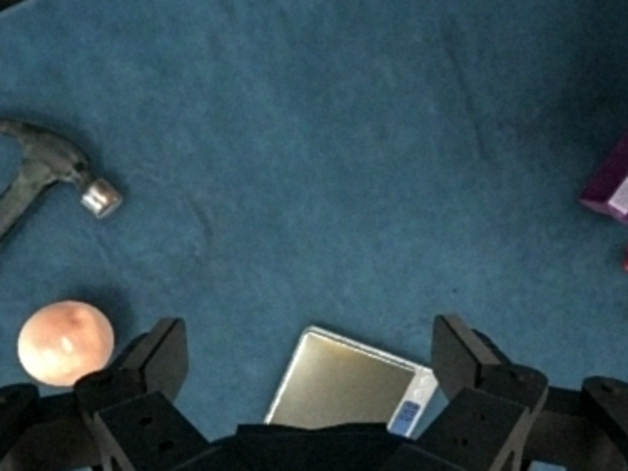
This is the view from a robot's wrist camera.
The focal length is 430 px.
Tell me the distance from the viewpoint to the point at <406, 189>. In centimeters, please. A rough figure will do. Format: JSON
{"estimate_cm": 32}
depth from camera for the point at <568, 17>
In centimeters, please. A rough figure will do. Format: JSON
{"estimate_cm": 31}
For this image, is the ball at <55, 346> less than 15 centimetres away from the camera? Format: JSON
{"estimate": false}
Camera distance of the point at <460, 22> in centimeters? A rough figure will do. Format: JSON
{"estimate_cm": 30}
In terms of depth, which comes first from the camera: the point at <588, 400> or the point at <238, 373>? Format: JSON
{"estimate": "point at <588, 400>"}
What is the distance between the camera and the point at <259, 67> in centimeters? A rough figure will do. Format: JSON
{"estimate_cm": 31}
